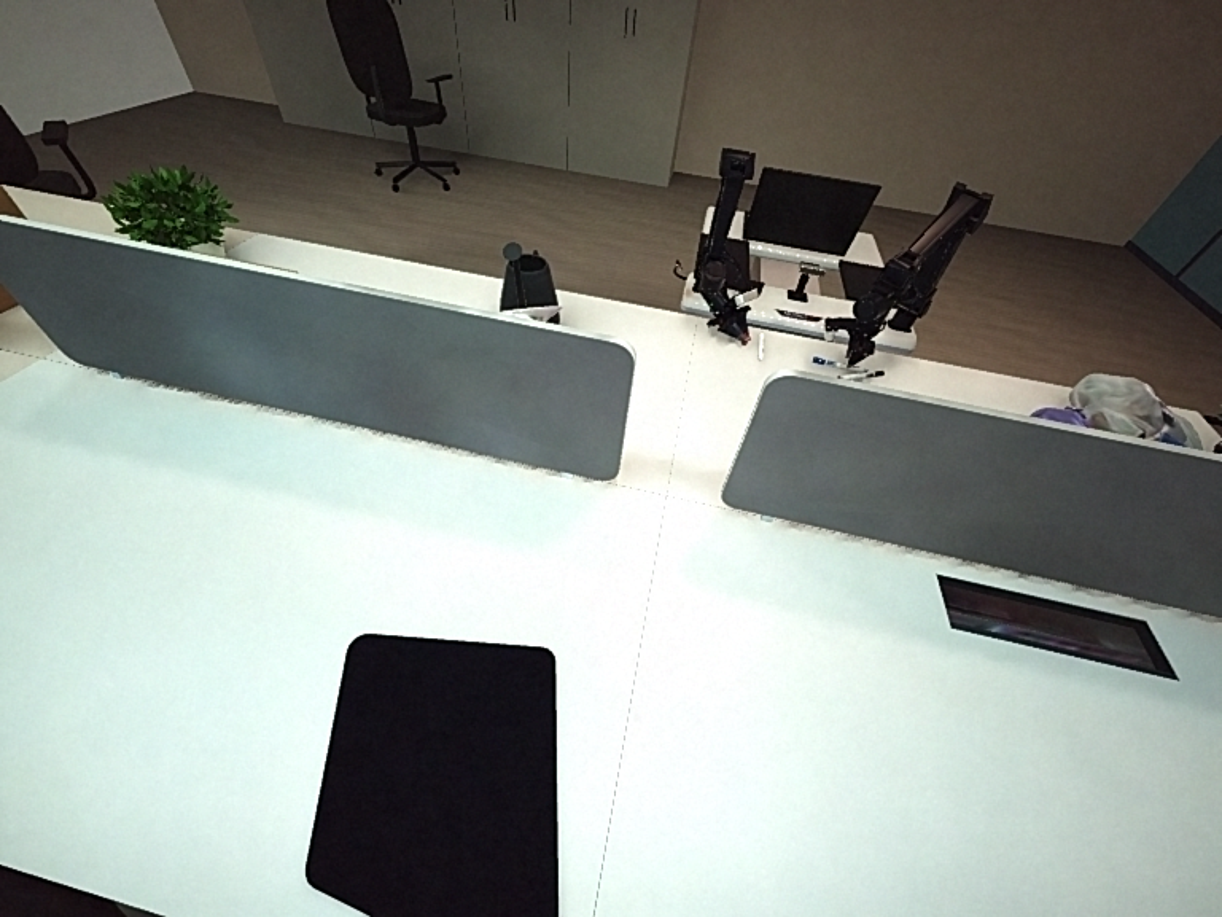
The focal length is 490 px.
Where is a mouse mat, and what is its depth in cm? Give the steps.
Location: (411, 745)
Edge pixels: (323, 775), (556, 775)
Size in pixels = 556 − 323 = 233 px
Actual size ≈ 29.2 cm
Distance = focal length × actual size / size in pixels = 490 × 29.2 / 233 = 61.4 cm
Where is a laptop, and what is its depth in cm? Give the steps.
Location: (793, 201)
Edge pixels: (752, 203), (862, 221)
Size in pixels = √((862 − 752)² + (221 − 203)²) = 111 px
Actual size ≈ 37.5 cm
Distance = focal length × actual size / size in pixels = 490 × 37.5 / 111 = 165.5 cm
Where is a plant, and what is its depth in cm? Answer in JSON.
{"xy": [207, 236], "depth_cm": 136.2}
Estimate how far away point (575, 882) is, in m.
0.573
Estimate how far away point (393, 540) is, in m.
0.856
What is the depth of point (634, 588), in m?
0.834
